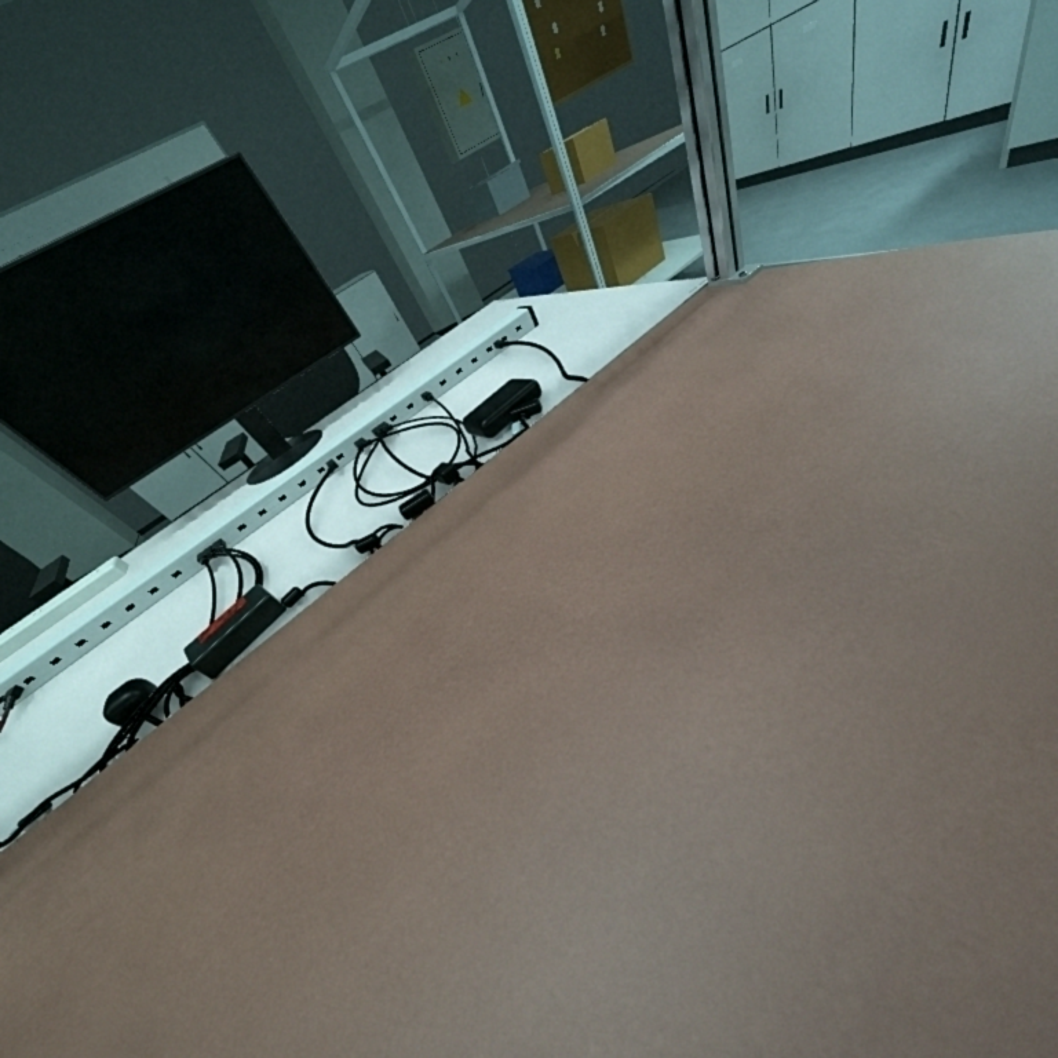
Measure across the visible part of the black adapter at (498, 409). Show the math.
Physical size ≈ 12.9 cm
Opposite edges: (464, 428), (541, 387)
Apparent size = √((541 − 464)² + (428 − 387)²) = 87 px
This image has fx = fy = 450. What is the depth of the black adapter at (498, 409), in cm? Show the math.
Distance = focal length × physical size ÷ apparent size = 450 × 12.9 ÷ 87 = 66.7 cm
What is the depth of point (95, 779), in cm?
45.8
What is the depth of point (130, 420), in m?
0.836
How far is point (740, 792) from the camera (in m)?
0.229
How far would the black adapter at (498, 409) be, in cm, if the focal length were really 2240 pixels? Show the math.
Distance = focal length × physical size ÷ apparent size = 2240 × 12.9 ÷ 87 = 332.1 cm
